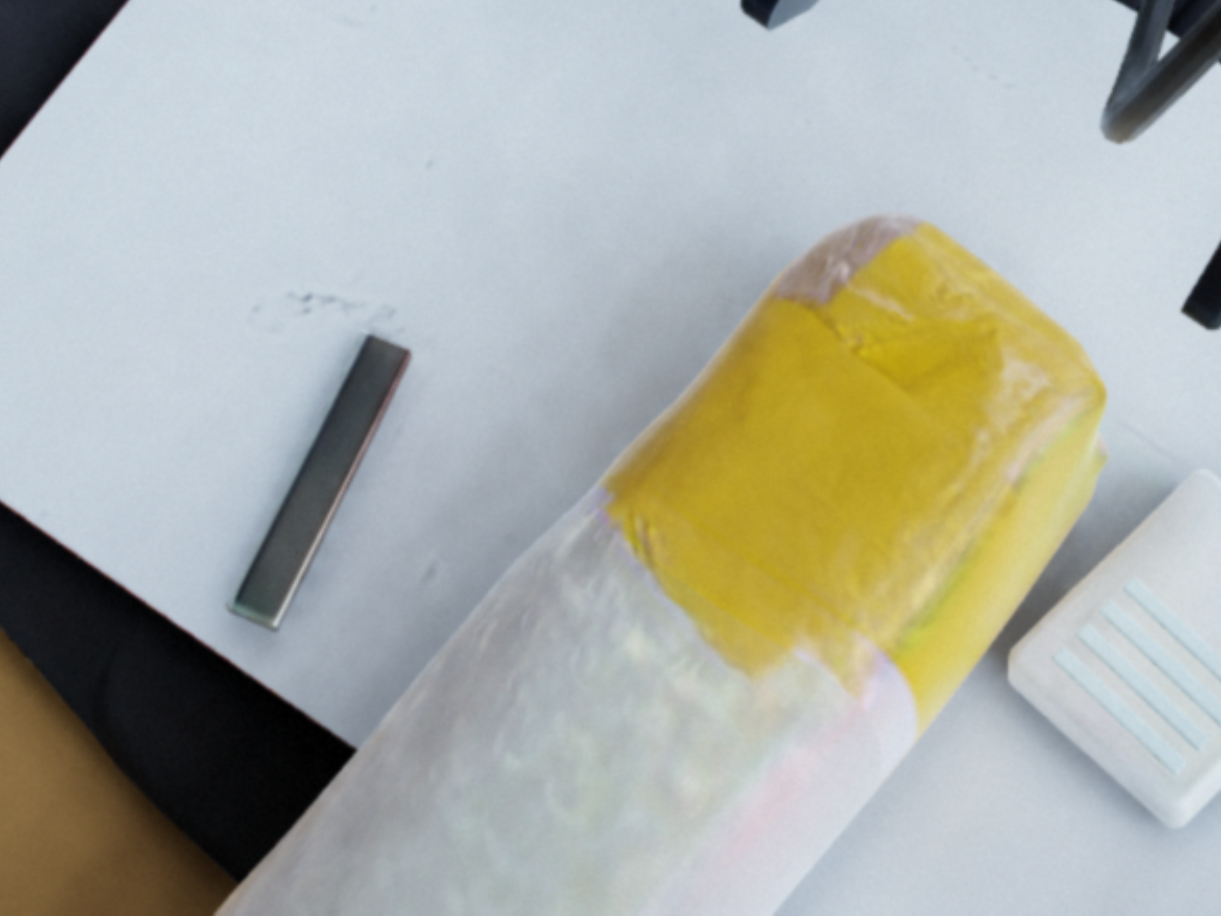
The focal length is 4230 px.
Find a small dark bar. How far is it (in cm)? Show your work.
Pixel: (261, 601)
Edges: (250, 621), (389, 340)
Apparent size = sqrt((389 - 250)^2 + (621 - 340)^2) = 313 px
Real size ≈ 5.9 cm
Depth = focal length * real size / apparent size = 4230 * 5.9 / 313 = 79.7 cm
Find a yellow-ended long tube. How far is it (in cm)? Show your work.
Pixel: (827, 432)
Edges: (540, 538), (859, 809)
Apparent size = sqrt((859 - 540)^2 + (809 - 538)^2) = 419 px
Real size ≈ 7.1 cm
Depth = focal length * real size / apparent size = 4230 * 7.1 / 419 = 71.7 cm
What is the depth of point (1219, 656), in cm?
74.6
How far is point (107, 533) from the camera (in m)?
0.78
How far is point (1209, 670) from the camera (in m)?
0.74
